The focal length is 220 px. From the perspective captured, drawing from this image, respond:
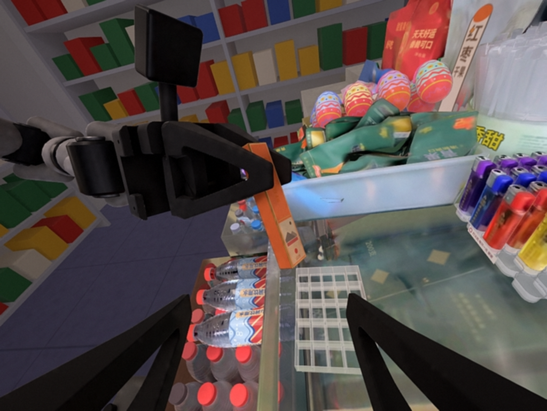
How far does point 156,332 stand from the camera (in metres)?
0.08

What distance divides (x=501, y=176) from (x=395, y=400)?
247 millimetres

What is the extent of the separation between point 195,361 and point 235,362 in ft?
0.27

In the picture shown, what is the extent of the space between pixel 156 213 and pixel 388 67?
698 millimetres

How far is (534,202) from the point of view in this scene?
0.20 metres

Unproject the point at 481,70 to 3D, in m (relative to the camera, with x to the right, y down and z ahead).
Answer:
(0.247, -0.159, 0.259)

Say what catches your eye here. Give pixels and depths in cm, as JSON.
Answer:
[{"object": "orange rectangular box", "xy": [278, 217], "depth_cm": 13.4}, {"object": "clear white tray", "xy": [340, 271], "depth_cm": 25.4}, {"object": "green snack bag", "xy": [333, 153], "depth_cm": 27.4}, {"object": "translucent snack bin", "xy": [428, 176], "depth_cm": 27.3}]

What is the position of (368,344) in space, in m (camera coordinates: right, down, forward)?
(0.040, 0.059, 0.092)

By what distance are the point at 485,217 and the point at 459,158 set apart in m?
0.07

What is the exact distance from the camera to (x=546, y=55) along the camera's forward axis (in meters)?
0.20

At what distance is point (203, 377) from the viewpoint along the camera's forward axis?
1.511 feet

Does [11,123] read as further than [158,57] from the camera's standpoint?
Yes

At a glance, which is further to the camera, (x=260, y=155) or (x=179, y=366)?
(x=179, y=366)

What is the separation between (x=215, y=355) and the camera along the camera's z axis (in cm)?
42.6

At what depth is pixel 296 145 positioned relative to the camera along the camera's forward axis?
1.119 ft

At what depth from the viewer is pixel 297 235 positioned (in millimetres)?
144

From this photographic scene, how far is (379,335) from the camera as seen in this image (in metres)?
0.08

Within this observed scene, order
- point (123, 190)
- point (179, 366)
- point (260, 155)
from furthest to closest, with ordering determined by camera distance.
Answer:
point (179, 366) → point (123, 190) → point (260, 155)
